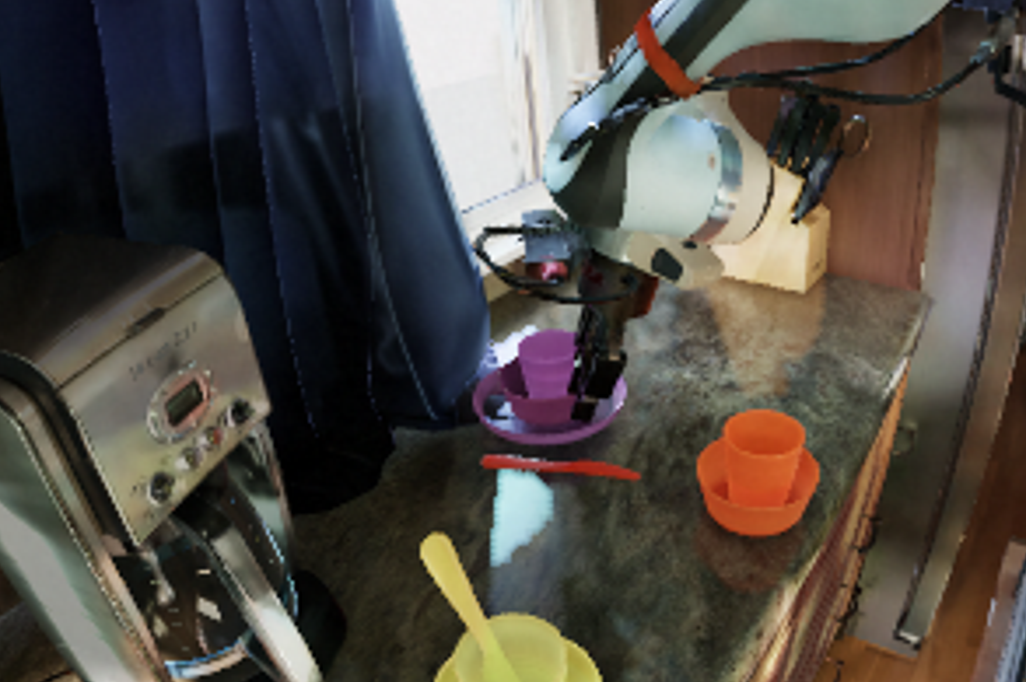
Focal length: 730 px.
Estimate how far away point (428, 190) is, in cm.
84.0
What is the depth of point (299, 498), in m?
0.744
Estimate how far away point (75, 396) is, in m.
0.334
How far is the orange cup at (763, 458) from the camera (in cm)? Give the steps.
Actual size ≈ 6.6 cm
Edge pixels: (725, 458), (797, 458)
Size in the image = 797 - 725 = 72 px
Depth = focal length · actual size / size in the image = 730 · 6.6 / 72 = 66.9 cm
